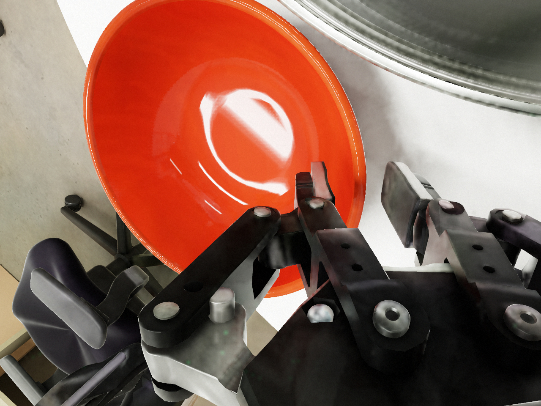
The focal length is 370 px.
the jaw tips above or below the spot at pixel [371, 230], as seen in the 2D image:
Above.
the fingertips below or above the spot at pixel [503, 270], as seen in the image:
Above.
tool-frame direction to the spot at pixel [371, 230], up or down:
Down.
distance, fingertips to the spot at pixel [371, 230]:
6.9 centimeters.
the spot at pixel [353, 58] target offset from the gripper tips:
0.4 centimeters right / 4.6 centimeters up / 4.9 centimeters forward.
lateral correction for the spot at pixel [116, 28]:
11.0 centimeters left.
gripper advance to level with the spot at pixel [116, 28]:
3.7 centimeters.
